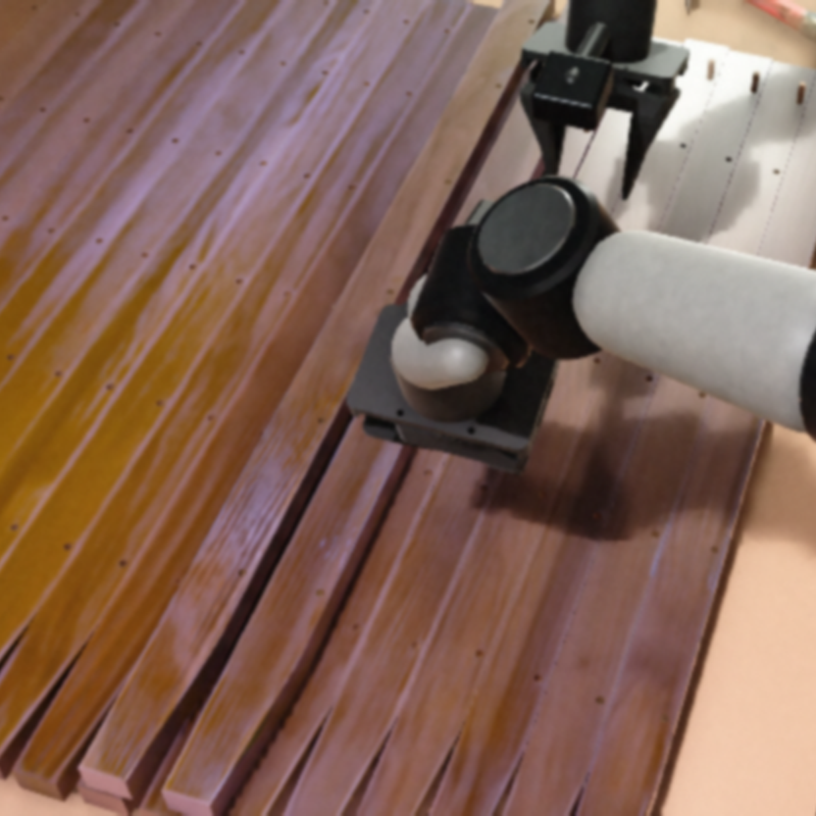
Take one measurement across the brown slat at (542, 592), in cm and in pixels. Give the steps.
Real span ≈ 4.0 cm
Endpoints: (518, 583), (577, 606)
Apparent span = √((577 − 518)² + (606 − 583)²) = 63 px
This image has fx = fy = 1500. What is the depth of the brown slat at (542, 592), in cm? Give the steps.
Distance from the camera = focal length × real span ÷ apparent span = 1500 × 4.0 ÷ 63 = 95.2 cm
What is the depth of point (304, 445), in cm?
98.8
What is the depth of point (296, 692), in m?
0.89
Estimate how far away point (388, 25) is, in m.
1.33
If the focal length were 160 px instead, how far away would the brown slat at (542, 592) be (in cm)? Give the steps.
Distance from the camera = focal length × real span ÷ apparent span = 160 × 4.0 ÷ 63 = 10.2 cm
